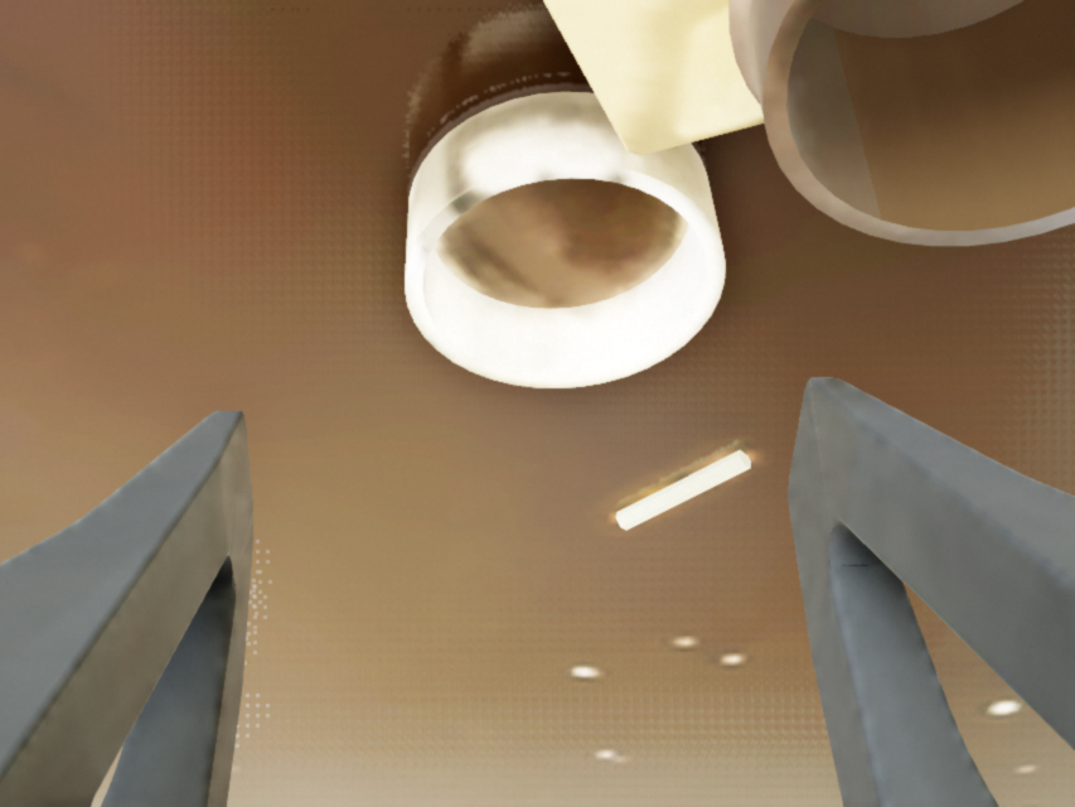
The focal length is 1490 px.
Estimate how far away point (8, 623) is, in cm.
8.8
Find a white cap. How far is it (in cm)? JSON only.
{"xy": [601, 246], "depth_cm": 17.6}
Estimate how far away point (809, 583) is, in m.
0.137
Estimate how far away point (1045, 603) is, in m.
0.089
